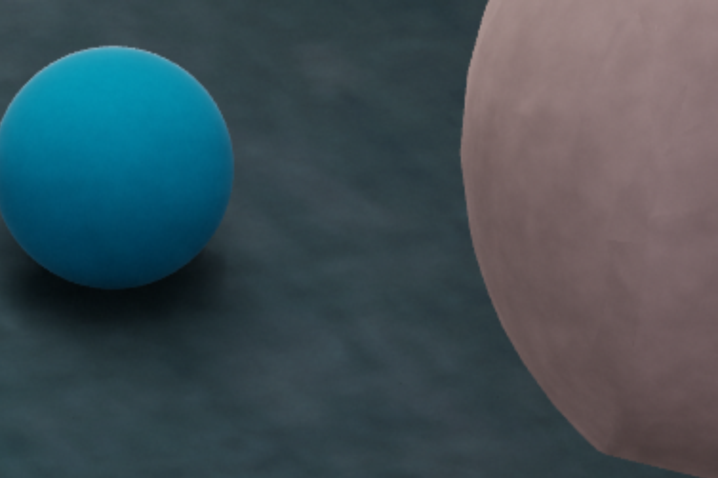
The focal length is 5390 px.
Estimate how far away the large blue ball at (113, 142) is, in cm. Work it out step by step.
True span ≈ 6.2 cm
Edges: (113, 45), (113, 288)
Span in the image = 288 - 45 = 243 px
Depth = focal length × true span / span in the image = 5390 × 6.2 / 243 = 137.5 cm
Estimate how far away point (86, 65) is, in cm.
137.0
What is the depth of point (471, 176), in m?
0.79
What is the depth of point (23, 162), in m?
1.37
